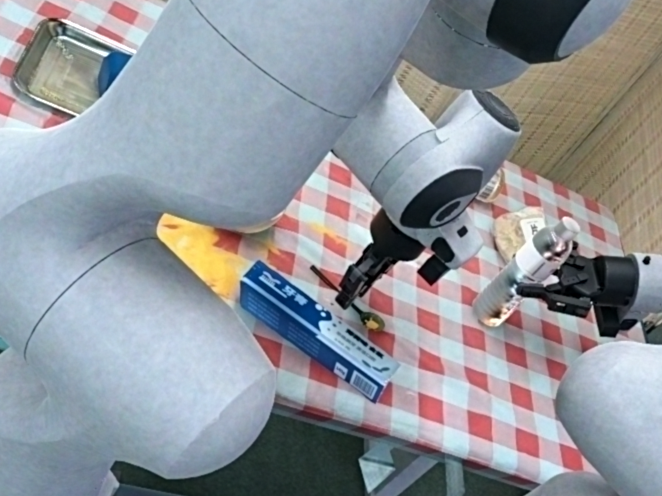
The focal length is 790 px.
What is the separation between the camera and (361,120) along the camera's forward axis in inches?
31.72

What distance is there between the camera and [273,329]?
1000mm

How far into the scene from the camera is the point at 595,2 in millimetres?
410

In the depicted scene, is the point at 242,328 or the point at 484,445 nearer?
the point at 242,328

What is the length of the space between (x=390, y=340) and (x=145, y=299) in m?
0.660

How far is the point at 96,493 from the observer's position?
0.632 m

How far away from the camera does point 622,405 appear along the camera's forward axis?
2.039 feet

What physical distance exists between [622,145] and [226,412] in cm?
161.4

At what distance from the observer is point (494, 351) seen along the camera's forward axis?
116.8 centimetres

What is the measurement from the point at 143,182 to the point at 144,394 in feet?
0.382

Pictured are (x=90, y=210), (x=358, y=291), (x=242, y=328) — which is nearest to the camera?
(x=90, y=210)

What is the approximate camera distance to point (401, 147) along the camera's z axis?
0.792 meters

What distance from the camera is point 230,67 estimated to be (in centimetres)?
38.2

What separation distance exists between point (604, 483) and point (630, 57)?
3.849ft

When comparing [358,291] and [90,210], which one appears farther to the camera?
[358,291]

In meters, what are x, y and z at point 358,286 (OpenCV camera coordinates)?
(0.035, 0.049, 0.970)

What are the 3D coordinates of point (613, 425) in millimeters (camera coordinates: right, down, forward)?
(232, 146, 623)
